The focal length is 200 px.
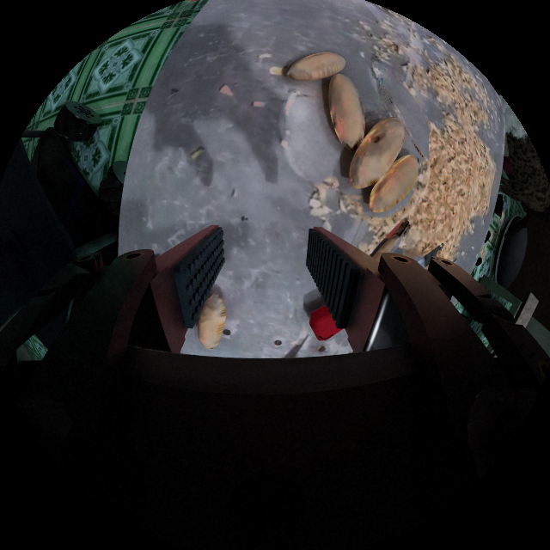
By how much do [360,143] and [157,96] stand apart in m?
0.198

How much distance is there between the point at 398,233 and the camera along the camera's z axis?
0.179 metres

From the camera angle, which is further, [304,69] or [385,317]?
[304,69]

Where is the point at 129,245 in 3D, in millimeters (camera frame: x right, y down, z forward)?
(-158, -32, 175)

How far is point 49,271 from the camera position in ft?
0.627

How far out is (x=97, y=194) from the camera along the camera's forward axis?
10.74 inches

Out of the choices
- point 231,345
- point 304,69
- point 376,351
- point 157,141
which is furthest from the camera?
point 231,345

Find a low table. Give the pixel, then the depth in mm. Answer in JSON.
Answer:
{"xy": [499, 289], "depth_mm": 461}

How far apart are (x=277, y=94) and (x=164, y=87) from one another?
4.42 inches

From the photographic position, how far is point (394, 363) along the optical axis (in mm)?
21

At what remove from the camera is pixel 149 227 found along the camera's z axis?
16.9 cm

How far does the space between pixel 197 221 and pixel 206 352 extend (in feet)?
0.555

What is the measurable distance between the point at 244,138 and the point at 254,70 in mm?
77

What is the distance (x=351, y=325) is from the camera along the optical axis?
0.190 feet

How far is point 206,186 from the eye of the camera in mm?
159

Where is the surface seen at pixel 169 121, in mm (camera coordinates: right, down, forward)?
(-98, -143, 128)

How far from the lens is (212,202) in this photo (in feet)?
0.544
